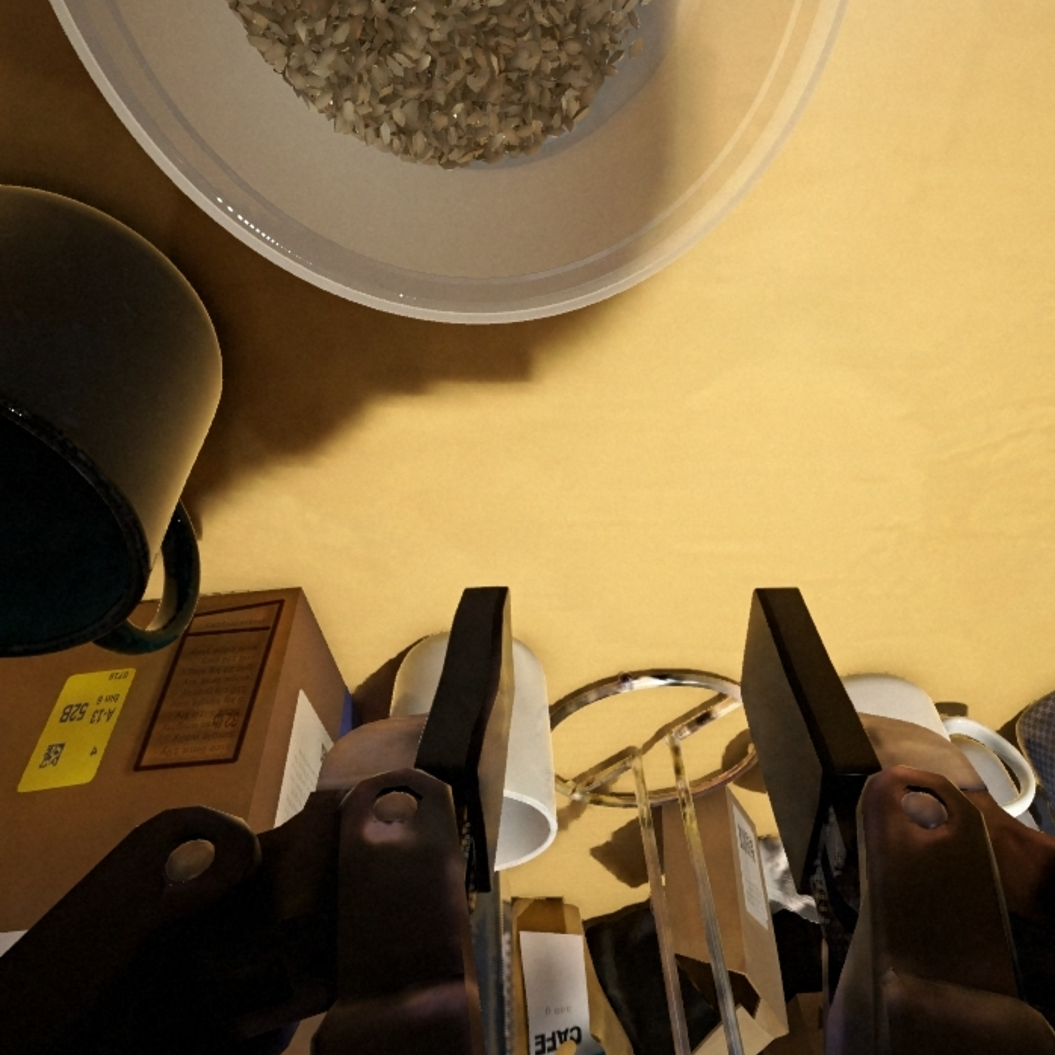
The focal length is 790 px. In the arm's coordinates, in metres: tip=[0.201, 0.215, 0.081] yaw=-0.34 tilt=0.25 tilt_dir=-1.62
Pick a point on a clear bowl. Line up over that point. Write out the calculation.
Clear bowl: pixel (732, 114)
Going straight down, the gripper lands at: (565, 221)
Gap right in the image ≈ 0.031 m
Gap up in the image ≈ 0.048 m
Image right, in the arm's axes = (cos(yaw), sin(yaw)) = (cos(-0.34), sin(-0.34)) = (0.943, -0.333)
Image up, in the arm's axes = (-sin(yaw), cos(yaw)) = (0.333, 0.943)
Move = gap right × image right + gap up × image up = 0.031 × (0.943, -0.333) + 0.048 × (0.333, 0.943) = (0.045, 0.035) m
New position = tip + move = (0.201, 0.215) + (0.045, 0.035) = (0.246, 0.250) m
Distance to move = √(0.045² + 0.035²) = 0.057 m
Lined up before moving (within 0.02 m)? 0.057 ≥ 0.02, so no
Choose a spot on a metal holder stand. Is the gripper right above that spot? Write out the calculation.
Metal holder stand: pixel (674, 753)
Going straight down, the gripper lands at: (565, 221)
Gap right in the image ≈ 0.054 m
Gap up in the image ≈ -0.282 m
Image right, in the arm's axes = (cos(yaw), sin(yaw)) = (cos(-0.34), sin(-0.34)) = (0.943, -0.333)
Image up, in the arm's axes = (-sin(yaw), cos(yaw)) = (0.333, 0.943)
Move = gap right × image right + gap up × image up = 0.054 × (0.943, -0.333) + (-0.282) × (0.333, 0.943) = (-0.043, -0.284) m
New position = tip + move = (0.201, 0.215) + (-0.043, -0.284) = (0.158, -0.069) m
Distance to move = √((-0.043)² + (-0.284)²) = 0.287 m
Lined up (within 0.02 m)? 0.287 ≥ 0.02, so no
